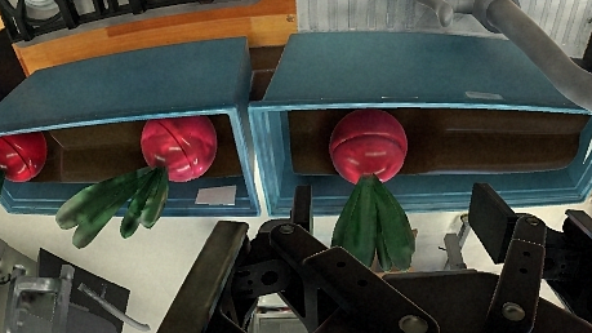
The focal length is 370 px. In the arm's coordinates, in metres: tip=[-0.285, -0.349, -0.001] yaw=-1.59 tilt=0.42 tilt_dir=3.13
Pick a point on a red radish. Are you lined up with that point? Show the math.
Red radish: pixel (366, 133)
Where the gripper would land: (372, 89)
Offset right in the picture ≈ -0.006 m
Offset up in the picture ≈ -0.013 m
Picture right, in the arm's axes = (cos(yaw), sin(yaw)) = (cos(-1.59), sin(-1.59)) = (-0.019, -1.000)
Picture up, in the arm's axes = (-sin(yaw), cos(yaw)) = (1.000, -0.019)
Move = offset right · picture right + offset up · picture up = -0.006 · (-0.019, -1.000) + (-0.013) · (1.000, -0.019) = (-0.013, 0.006) m
Goal = tip + move = (-0.285, -0.349) + (-0.013, 0.006) = (-0.298, -0.343) m
Length of the move = √((-0.013)² + 0.006²) = 0.014 m
Lined up (within 0.02 m)? 0.014 < 0.02, so yes
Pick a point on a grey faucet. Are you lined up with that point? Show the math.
Grey faucet: pixel (556, 67)
Where the gripper would land: (372, 89)
Offset right in the picture ≈ 0.097 m
Offset up in the picture ≈ 0.049 m
Picture right, in the arm's axes = (cos(yaw), sin(yaw)) = (cos(-1.59), sin(-1.59)) = (-0.019, -1.000)
Picture up, in the arm's axes = (-sin(yaw), cos(yaw)) = (1.000, -0.019)
Move = offset right · picture right + offset up · picture up = 0.097 · (-0.019, -1.000) + 0.049 · (1.000, -0.019) = (0.047, -0.098) m
Goal = tip + move = (-0.285, -0.349) + (0.047, -0.098) = (-0.238, -0.447) m
Length of the move = √(0.047² + (-0.098)²) = 0.109 m
Lined up (within 0.02 m)? 0.109 ≥ 0.02, so no
